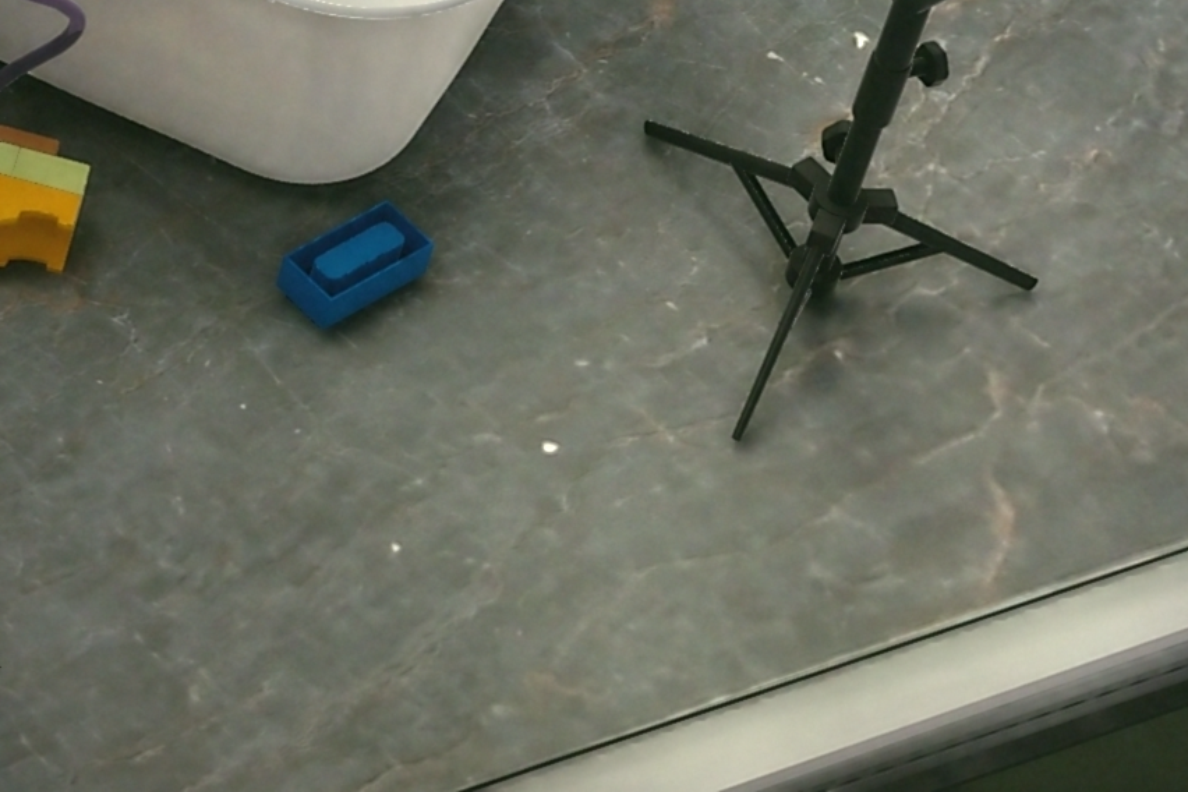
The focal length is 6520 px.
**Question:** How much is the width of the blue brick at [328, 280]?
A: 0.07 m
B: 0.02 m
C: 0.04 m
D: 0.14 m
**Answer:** C

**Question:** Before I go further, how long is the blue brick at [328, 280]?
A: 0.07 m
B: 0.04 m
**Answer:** A

